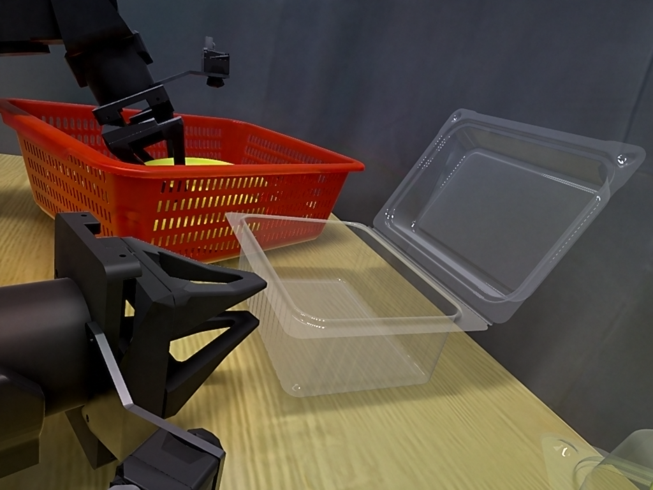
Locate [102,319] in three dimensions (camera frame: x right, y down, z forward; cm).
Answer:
(-8.6, 2.9, 16.6)

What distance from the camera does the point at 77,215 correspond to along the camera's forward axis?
19.5 centimetres

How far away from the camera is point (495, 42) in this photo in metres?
0.46

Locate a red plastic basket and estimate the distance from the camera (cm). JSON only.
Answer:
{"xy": [127, 219], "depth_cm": 34.4}

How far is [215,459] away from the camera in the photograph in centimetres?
13.9

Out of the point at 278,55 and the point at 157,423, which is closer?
the point at 157,423

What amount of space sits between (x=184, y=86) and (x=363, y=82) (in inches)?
11.18

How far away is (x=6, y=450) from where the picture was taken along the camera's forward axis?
0.16 metres

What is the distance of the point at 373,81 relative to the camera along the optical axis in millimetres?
656

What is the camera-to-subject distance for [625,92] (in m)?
0.33

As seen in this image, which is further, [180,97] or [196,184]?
[180,97]

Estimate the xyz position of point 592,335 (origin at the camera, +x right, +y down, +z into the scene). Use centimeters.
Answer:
(21.4, 7.3, 34.6)

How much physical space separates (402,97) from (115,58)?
35.5 cm

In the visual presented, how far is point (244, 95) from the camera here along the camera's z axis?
0.71m

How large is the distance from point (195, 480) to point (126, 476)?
0.02m

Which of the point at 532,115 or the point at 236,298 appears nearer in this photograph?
the point at 236,298

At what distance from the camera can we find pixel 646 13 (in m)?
0.32

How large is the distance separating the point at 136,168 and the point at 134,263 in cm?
16.8
